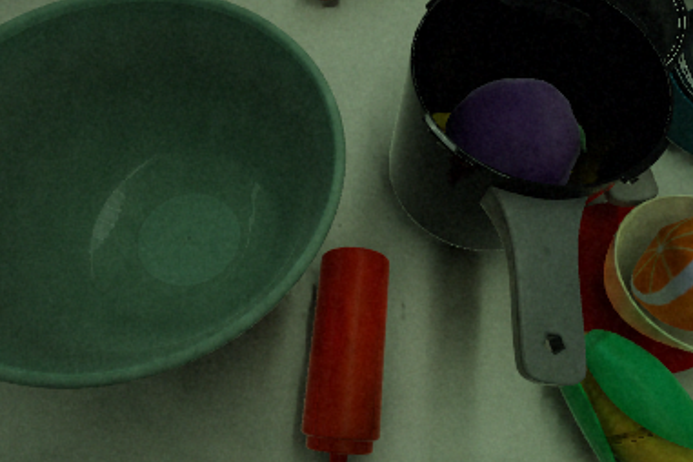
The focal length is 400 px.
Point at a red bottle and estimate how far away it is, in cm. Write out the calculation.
Pixel: (339, 310)
Opposite edges: (307, 373), (383, 377)
Apparent size = sqrt((383 - 307)^2 + (377 - 373)^2) = 76 px
True size ≈ 3.5 cm
Depth = focal length * true size / apparent size = 400 * 3.5 / 76 = 18.4 cm
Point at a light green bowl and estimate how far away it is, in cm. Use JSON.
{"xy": [60, 197], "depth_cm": 19.9}
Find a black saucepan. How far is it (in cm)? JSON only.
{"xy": [621, 68], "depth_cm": 19.2}
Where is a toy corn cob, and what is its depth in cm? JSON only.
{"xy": [641, 411], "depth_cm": 16.4}
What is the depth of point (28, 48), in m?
0.170
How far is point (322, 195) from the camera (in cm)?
15.5
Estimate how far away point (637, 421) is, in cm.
16.5
